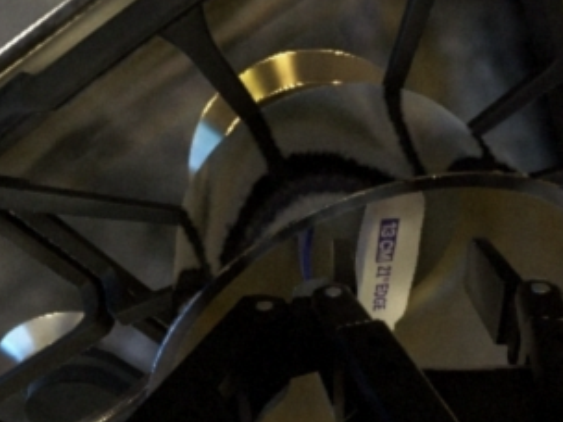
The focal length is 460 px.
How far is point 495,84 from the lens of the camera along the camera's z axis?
0.804 feet

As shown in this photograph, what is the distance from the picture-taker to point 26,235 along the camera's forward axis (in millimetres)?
250

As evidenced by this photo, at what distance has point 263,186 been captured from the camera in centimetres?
14.1

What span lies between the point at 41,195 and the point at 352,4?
185 mm

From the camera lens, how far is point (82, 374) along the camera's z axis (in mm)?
335

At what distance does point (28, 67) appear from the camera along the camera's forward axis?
0.679 ft

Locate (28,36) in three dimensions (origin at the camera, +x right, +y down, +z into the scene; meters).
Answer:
(-0.095, -0.066, 0.190)

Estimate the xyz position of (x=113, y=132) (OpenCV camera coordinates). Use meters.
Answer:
(-0.094, -0.044, 0.277)

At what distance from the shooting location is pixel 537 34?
0.689 ft

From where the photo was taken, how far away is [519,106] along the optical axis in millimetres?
217

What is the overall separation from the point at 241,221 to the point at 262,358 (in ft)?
0.130

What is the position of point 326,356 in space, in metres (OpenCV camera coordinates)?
(0.013, 0.040, 0.121)

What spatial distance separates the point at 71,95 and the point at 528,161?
251mm

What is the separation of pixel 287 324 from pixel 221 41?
0.185 metres

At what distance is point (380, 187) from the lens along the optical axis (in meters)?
0.107

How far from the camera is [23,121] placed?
0.195 meters
